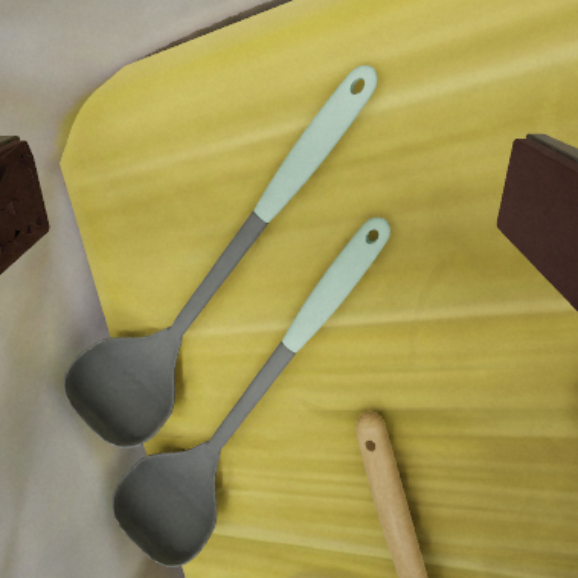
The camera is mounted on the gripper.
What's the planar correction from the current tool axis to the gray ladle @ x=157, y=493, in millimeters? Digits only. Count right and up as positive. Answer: (-112, -332)
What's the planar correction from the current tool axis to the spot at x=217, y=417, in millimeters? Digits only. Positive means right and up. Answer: (-58, -258)
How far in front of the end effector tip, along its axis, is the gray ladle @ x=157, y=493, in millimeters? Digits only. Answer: 168
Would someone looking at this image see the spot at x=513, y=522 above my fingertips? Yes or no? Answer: no
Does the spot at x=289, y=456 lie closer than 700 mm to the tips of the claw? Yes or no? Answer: yes
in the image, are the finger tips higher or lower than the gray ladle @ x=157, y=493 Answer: higher
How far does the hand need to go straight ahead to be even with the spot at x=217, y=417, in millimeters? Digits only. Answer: 181
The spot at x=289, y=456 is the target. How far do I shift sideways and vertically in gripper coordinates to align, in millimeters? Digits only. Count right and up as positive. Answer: (-1, -274)
